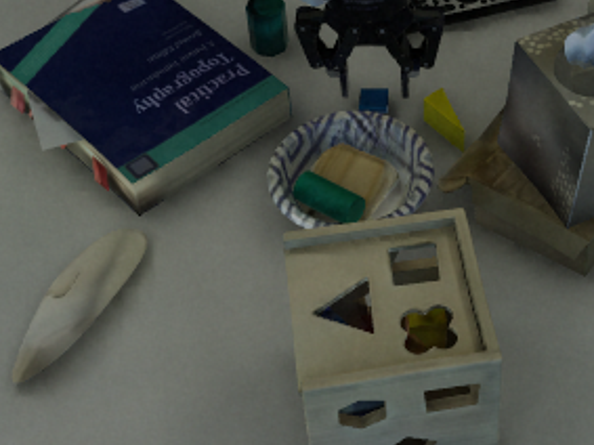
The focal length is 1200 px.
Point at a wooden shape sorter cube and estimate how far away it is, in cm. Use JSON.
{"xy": [450, 410], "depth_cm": 86.3}
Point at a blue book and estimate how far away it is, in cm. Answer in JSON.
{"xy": [194, 95], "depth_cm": 115.4}
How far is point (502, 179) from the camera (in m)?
1.06
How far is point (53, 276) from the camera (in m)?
1.05
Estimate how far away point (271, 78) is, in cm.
117.3
